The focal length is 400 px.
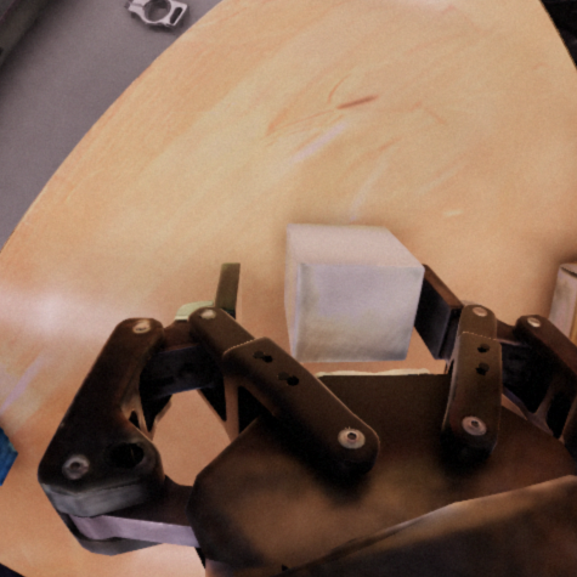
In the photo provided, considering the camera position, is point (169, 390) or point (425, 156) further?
point (425, 156)

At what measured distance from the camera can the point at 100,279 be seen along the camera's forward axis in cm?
17.8

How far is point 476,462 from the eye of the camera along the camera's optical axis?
0.067 metres

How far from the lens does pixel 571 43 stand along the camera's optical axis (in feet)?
2.854

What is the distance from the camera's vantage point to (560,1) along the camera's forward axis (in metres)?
0.781

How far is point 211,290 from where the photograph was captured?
0.186 metres

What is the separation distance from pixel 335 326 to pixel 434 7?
0.468 ft

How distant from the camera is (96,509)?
58mm

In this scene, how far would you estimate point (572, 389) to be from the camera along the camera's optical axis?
89mm

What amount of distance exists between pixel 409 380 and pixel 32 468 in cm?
29.0

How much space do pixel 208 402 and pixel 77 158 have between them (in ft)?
0.400

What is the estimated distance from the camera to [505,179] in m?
0.171

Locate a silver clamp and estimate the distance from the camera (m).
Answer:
(141, 1), 0.273 m

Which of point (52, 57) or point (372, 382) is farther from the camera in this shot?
point (52, 57)

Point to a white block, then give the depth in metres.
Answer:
(362, 300), 0.137 metres

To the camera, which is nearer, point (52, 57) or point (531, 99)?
point (531, 99)

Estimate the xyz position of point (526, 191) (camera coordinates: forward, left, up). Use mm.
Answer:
(174, -121, 50)

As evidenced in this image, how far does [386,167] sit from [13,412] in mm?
266

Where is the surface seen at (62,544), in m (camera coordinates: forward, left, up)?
(0.291, 0.220, -0.252)
